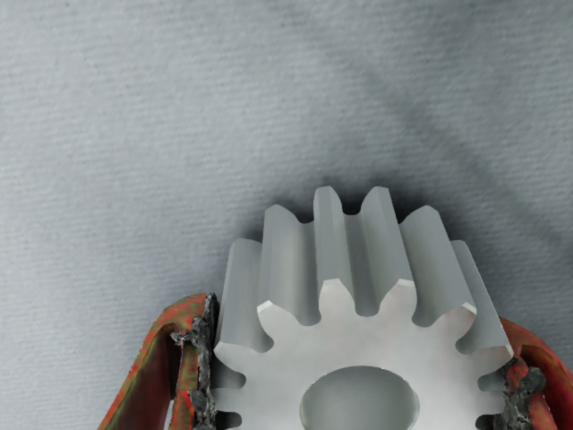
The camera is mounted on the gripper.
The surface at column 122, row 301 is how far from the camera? 11.5 cm.
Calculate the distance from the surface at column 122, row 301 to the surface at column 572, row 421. 7.4 cm.
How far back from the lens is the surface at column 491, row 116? 9.8 cm.
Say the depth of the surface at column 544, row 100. 9.7 cm.
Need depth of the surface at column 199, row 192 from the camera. 10.4 cm.
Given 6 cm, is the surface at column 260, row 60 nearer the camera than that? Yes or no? No.
